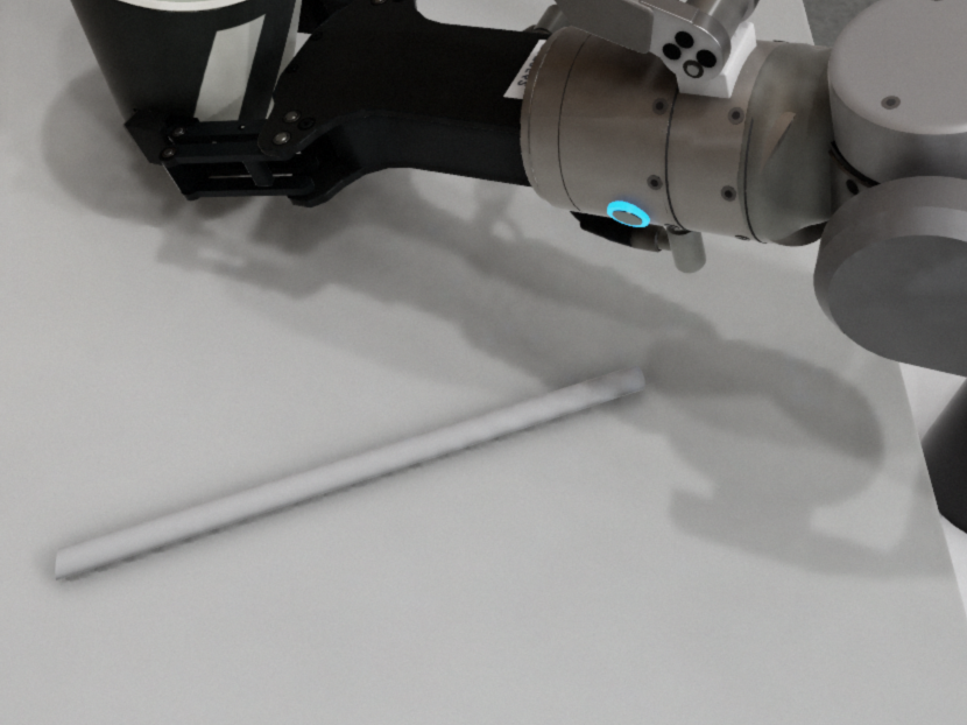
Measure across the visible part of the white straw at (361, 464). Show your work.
Actual span ≈ 20.8 cm
Edge pixels: (55, 565), (643, 373)
Span in pixels = √((643 - 55)² + (565 - 373)²) = 619 px
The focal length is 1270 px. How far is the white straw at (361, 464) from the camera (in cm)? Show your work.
Depth = focal length × actual span / span in pixels = 1270 × 20.8 / 619 = 42.7 cm
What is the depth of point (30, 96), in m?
0.495
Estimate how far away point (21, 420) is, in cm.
42.7
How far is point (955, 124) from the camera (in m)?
0.309
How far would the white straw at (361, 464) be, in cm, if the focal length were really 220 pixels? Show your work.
Depth = focal length × actual span / span in pixels = 220 × 20.8 / 619 = 7.4 cm
